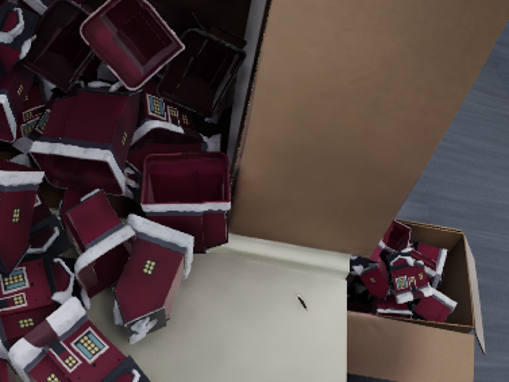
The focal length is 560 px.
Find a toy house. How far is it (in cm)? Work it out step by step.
Position in the image: (165, 271)
Edges: (137, 341), (163, 225)
Size in the image = √((163 − 137)² + (341 − 225)²) = 119 px
Actual size ≈ 12.1 cm
Depth = focal length × actual size ÷ size in the image = 560 × 12.1 ÷ 119 = 56.9 cm
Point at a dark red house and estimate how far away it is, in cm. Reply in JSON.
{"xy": [96, 375], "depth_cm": 50.7}
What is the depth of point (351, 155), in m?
0.534
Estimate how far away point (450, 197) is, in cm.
176.4
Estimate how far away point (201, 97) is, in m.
0.656
